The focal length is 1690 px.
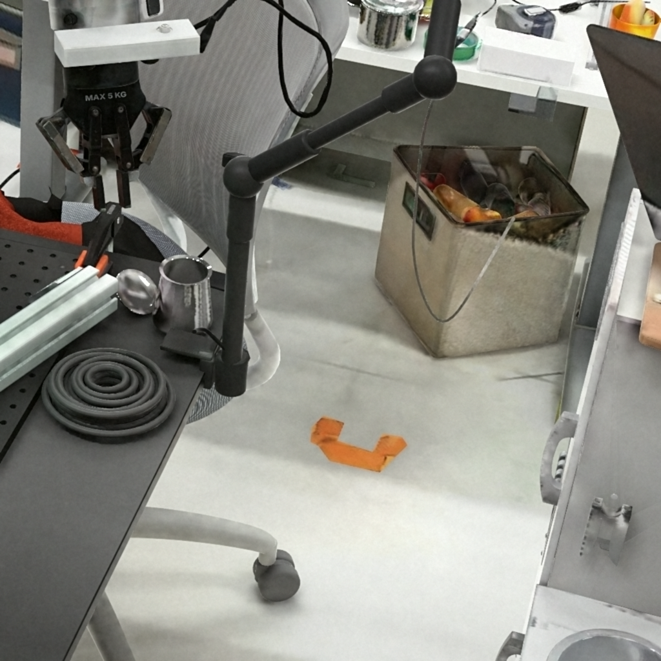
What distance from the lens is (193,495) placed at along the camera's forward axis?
2.713 meters

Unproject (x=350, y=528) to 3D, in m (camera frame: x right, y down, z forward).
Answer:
(0.032, 0.315, 2.692)

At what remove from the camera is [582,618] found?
190.8 cm

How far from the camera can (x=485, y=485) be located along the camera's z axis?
110.96 inches

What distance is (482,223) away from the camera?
2931mm

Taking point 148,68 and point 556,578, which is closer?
point 556,578

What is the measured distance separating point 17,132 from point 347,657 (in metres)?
1.617

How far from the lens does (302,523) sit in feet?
8.821

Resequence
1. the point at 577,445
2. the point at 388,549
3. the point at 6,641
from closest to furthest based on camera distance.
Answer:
the point at 6,641, the point at 577,445, the point at 388,549

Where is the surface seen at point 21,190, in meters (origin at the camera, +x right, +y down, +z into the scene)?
(-0.587, -0.267, 3.212)

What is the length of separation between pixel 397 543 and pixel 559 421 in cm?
86.6

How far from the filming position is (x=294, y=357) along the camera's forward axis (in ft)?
10.019

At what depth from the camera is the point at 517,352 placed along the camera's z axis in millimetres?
3148

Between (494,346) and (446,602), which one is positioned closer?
(446,602)

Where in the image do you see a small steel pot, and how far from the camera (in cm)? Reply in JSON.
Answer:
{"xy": [185, 307], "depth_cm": 170.5}

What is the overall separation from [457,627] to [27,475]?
1147 mm

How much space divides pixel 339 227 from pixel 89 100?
1.795 metres

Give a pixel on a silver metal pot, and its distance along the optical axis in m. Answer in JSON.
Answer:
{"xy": [384, 31], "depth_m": 2.623}

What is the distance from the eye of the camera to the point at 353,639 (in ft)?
8.173
